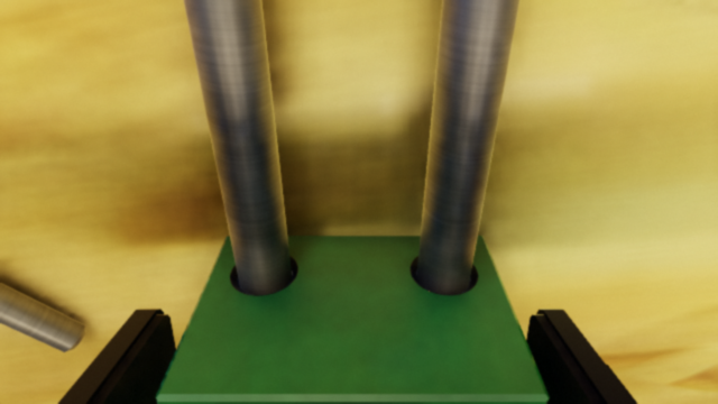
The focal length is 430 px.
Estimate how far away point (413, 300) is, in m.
0.106
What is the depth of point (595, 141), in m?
0.114
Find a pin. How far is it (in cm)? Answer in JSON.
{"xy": [72, 333], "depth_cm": 14.3}
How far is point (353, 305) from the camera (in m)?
0.104
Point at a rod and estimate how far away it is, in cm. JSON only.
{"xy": [248, 157], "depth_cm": 9.0}
